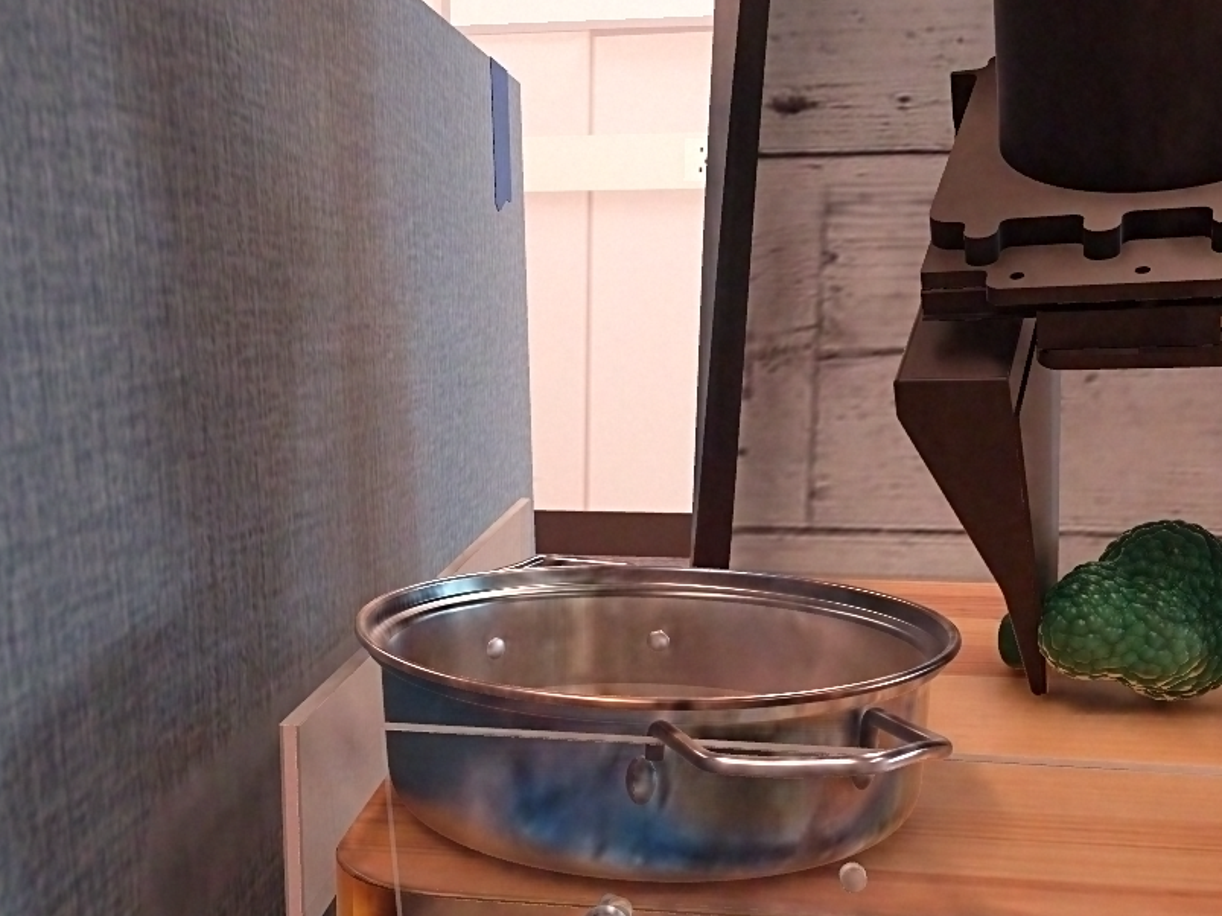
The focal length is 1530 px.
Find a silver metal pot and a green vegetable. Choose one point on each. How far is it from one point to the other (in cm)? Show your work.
Silver metal pot: pixel (609, 612), depth ~ 30.2 cm
Green vegetable: pixel (1105, 629), depth ~ 29.9 cm
Offset in the image plane ~ 9.6 cm
Depth offset = 30.2 - 29.9 = 0.3 cm
Total distance = sqrt(offset in the image plane**2 + depth offset**2) = sqrt(9.6**2 + 0.3**2) = 9.6 cm
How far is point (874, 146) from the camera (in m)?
0.42
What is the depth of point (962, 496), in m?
0.30
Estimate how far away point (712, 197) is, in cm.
42.2
